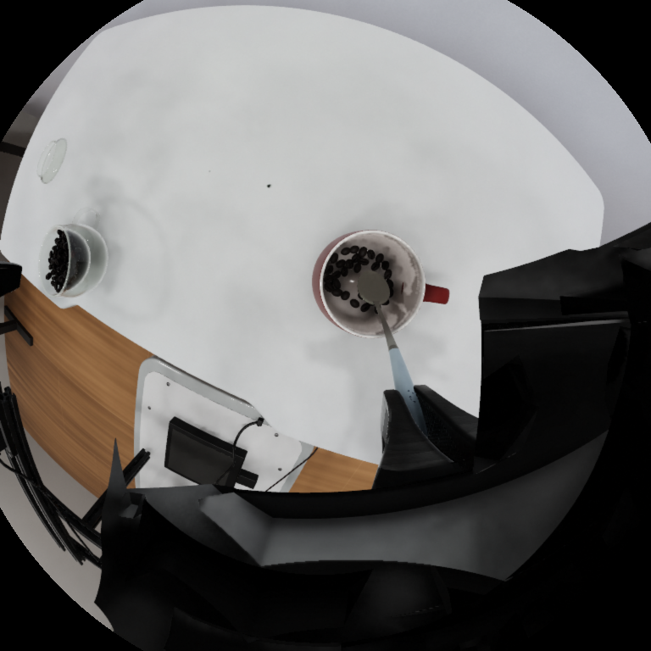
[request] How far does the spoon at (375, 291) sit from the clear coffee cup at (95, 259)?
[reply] 32.2 centimetres
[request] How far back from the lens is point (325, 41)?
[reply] 19.6 centimetres.
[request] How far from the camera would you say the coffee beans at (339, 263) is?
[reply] 24.7 centimetres from the camera.
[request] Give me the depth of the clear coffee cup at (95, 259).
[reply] Around 21.4 centimetres.
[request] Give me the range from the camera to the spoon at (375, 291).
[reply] It's 20.8 centimetres away.
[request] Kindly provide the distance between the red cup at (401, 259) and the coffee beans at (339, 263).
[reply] Best guess: 6.1 centimetres.
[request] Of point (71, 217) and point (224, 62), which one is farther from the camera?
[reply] Point (71, 217), by depth.
